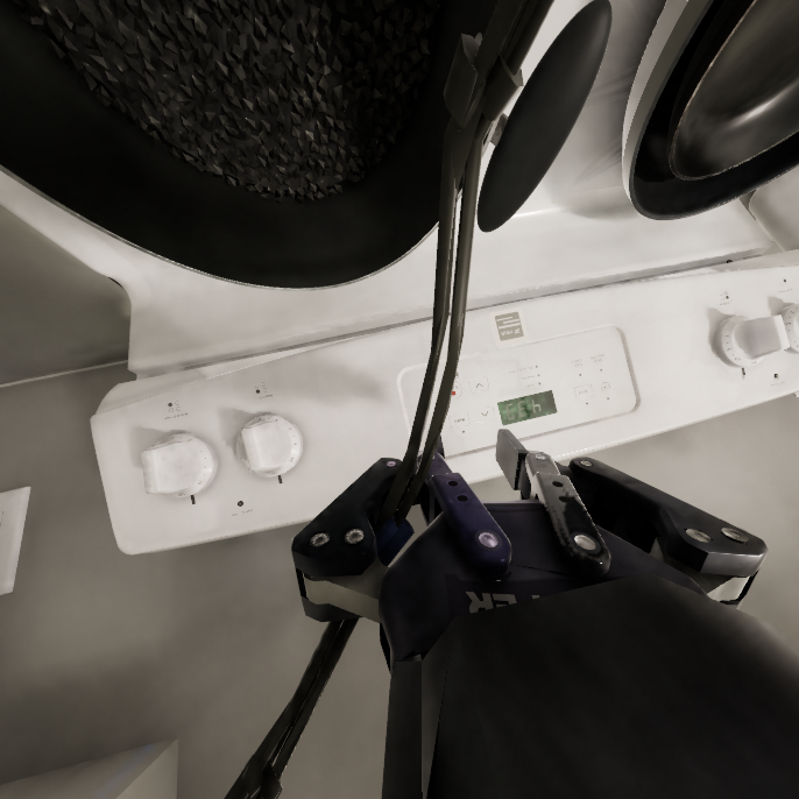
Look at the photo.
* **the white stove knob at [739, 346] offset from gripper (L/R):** Right: 28.7 cm
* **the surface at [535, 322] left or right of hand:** Right
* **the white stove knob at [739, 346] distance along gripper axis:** 10.9 cm
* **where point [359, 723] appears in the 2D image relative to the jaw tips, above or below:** Below
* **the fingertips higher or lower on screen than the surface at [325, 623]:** Higher
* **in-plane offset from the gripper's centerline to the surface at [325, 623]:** Left: 13.0 cm / down: 22.4 cm
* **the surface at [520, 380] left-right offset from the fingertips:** Right: 6.7 cm
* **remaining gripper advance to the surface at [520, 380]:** 9.5 cm
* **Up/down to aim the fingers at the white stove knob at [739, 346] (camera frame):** Up
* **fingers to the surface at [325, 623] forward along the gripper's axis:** 3.5 cm
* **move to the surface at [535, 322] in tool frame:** Right: 8.2 cm / up: 7.6 cm / forward: 11.4 cm
